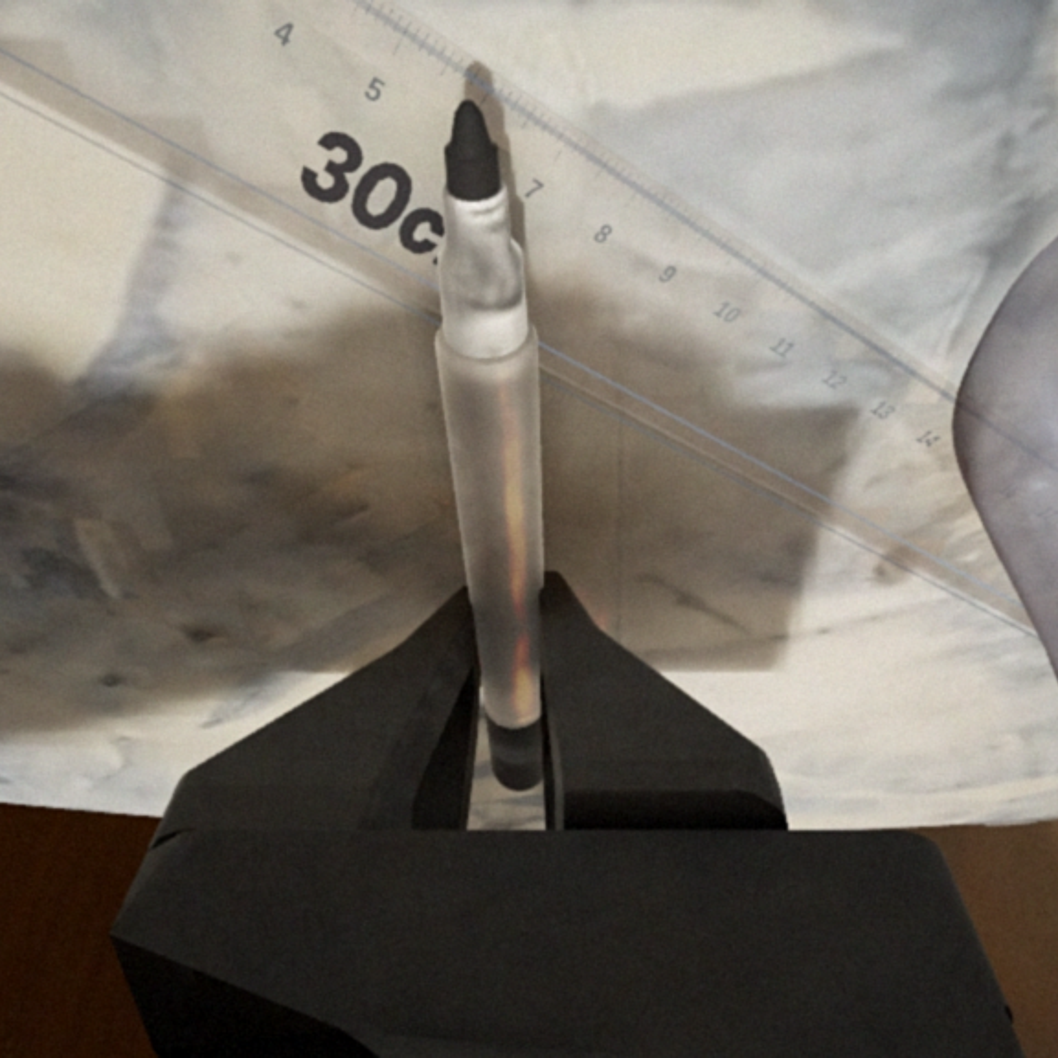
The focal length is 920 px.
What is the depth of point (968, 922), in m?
0.074
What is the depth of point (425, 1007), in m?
0.071
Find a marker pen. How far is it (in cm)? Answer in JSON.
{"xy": [478, 434], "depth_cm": 11.0}
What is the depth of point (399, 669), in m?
0.114
